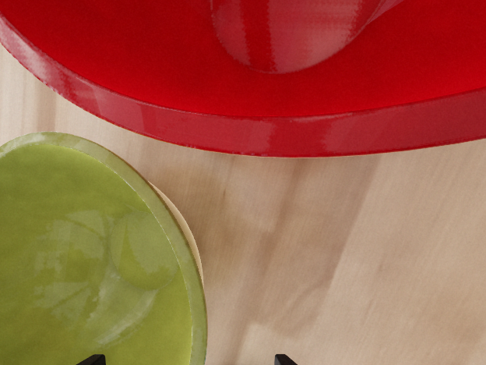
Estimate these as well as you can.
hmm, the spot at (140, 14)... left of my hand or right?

left

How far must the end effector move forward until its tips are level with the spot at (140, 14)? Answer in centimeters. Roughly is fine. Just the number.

6

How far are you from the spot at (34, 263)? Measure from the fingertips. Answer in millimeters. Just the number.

175

